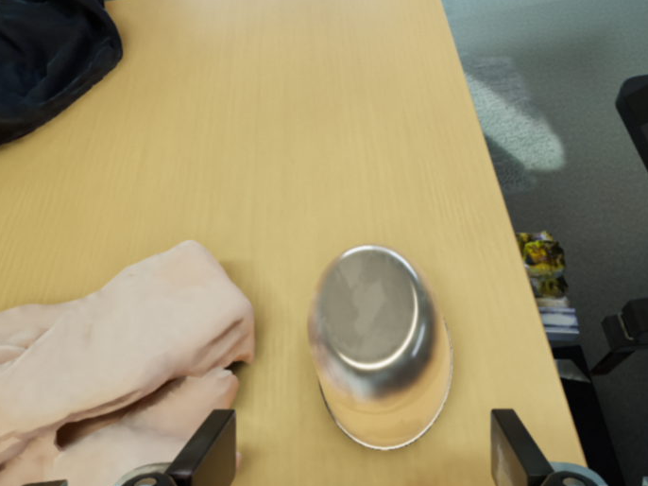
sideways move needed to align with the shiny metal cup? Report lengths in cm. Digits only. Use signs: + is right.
0.3
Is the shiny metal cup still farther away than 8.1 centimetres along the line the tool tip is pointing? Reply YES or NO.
NO
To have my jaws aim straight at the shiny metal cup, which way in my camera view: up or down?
up
